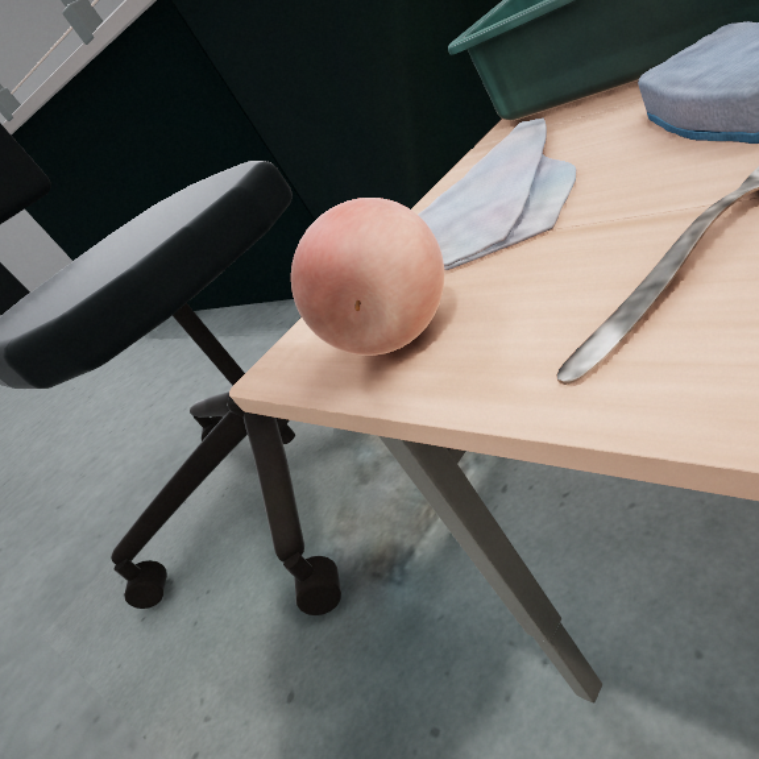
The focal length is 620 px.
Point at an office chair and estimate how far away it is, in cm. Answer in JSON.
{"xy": [168, 235], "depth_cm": 75.9}
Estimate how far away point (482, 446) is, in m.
0.243
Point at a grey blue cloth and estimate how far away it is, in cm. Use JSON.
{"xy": [510, 199], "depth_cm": 37.7}
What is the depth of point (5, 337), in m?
0.755
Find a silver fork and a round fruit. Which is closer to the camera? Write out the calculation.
Silver fork: pixel (672, 260), depth ~ 24.7 cm
Round fruit: pixel (398, 280), depth ~ 27.6 cm
Comparison: 24.7 < 27.6
Answer: silver fork
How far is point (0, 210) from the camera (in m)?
1.009
